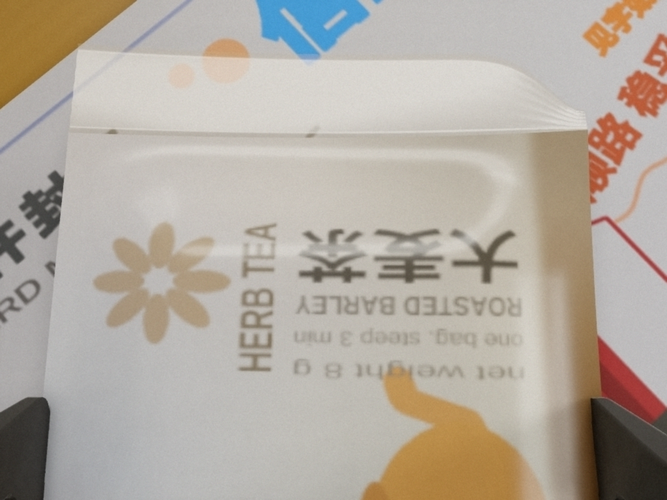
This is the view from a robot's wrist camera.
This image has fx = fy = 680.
The spot at [631, 328] has a depth from the camera of 14.9 centimetres.
Measured from the camera, the closer of the spot at [466, 409] and the spot at [596, 277] is the spot at [466, 409].
The camera depth at the spot at [247, 185] is 11.2 centimetres.
